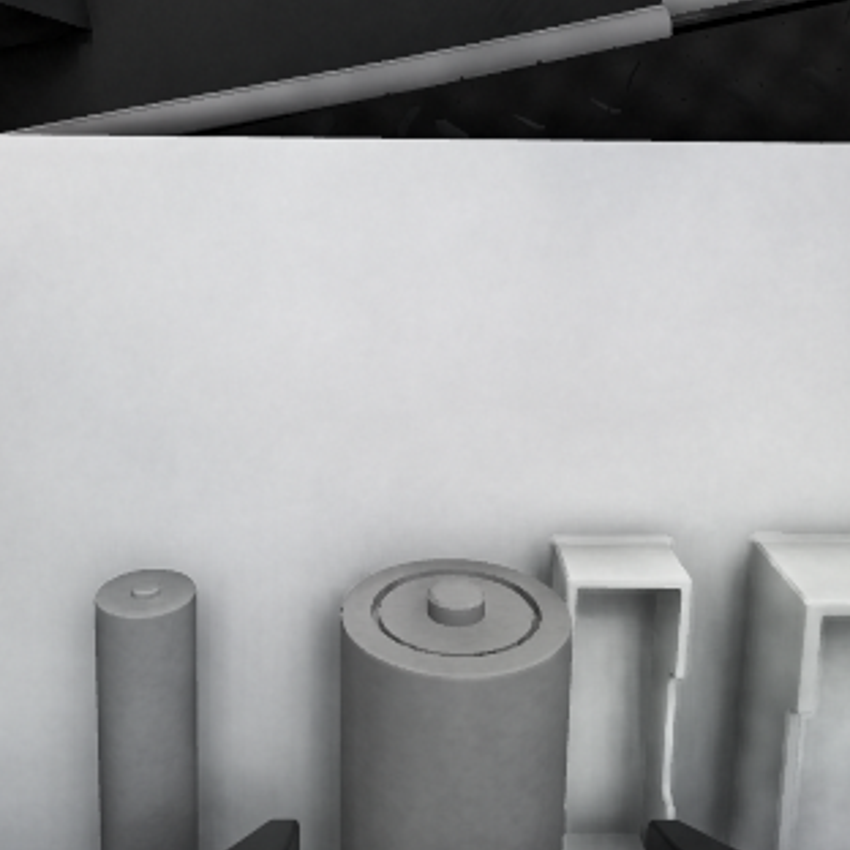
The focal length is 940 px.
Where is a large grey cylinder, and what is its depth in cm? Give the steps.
Pixel: (456, 796)
Opposite edges: (341, 754), (565, 754)
Span in the image = 565 - 341 = 224 px
Physical span ≈ 3.1 cm
Depth = focal length × physical span / span in the image = 940 × 3.1 / 224 = 13.0 cm
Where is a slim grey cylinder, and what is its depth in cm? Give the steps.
Pixel: (162, 638)
Opposite edges: (98, 741), (195, 740)
Span in the image = √((195 - 98)² + (741 - 740)²) = 97 px
Physical span ≈ 1.4 cm
Depth = focal length × physical span / span in the image = 940 × 1.4 / 97 = 13.6 cm
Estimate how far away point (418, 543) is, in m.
0.150
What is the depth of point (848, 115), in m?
0.144
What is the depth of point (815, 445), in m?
0.147
